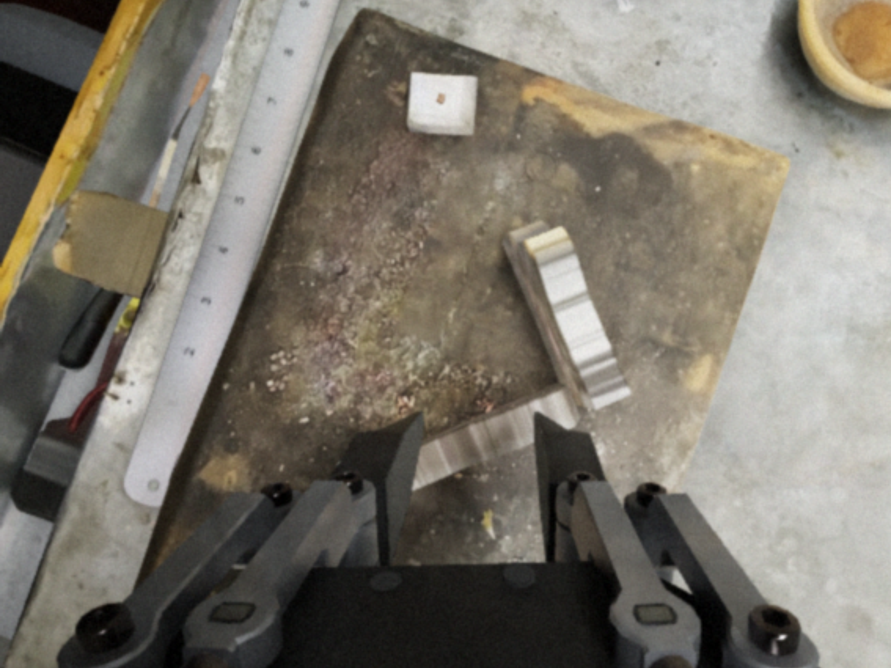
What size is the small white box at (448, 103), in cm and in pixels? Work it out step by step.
True span ≈ 3.0 cm
Opposite edges: (407, 101), (475, 105)
Span in the image = √((475 − 407)² + (105 − 101)²) = 68 px
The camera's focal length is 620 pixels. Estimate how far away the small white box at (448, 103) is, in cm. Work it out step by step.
Distance = focal length × true span / span in the image = 620 × 3.0 / 68 = 27.4 cm
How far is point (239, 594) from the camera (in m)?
0.079
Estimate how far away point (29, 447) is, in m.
0.497
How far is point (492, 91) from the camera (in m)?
0.278
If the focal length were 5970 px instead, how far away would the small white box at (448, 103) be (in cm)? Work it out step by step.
Distance = focal length × true span / span in the image = 5970 × 3.0 / 68 = 263.4 cm
